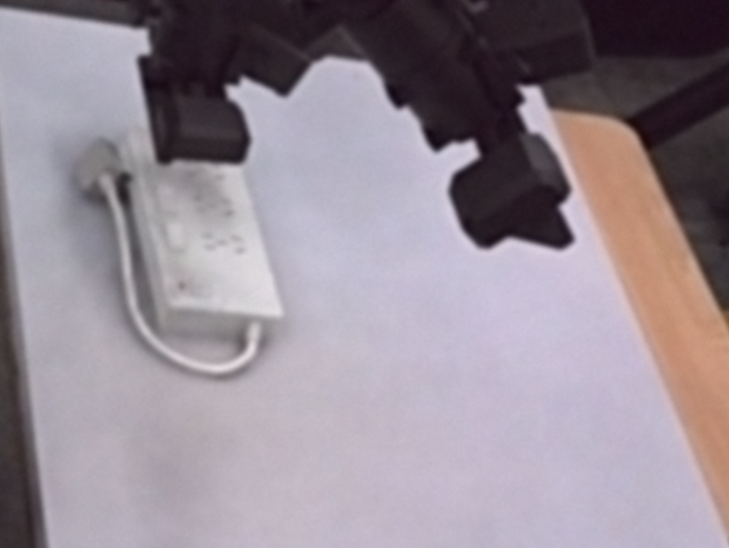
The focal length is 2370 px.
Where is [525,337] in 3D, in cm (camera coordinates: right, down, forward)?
(12.1, 4.8, 179.5)

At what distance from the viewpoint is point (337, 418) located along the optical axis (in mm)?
1654

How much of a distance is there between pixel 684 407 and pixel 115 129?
1.603ft

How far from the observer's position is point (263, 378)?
1.66 metres

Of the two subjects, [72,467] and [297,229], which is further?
[297,229]

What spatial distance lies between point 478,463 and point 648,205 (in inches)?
17.50

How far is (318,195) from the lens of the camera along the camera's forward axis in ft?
6.09

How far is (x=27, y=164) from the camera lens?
1.77 metres

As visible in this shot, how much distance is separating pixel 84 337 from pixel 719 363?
53.4cm

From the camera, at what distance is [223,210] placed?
1760 millimetres

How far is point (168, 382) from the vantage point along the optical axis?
1.63 metres

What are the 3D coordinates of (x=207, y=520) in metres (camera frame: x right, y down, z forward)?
(-0.102, 0.160, 1.535)

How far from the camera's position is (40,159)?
1783mm

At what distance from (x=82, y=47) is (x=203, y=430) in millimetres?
446

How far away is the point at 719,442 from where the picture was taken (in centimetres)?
180.3

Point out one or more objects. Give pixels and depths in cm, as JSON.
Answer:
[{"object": "white power strip", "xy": [218, 259], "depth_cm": 171.2}, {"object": "power plug", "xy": [104, 167], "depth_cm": 174.6}]
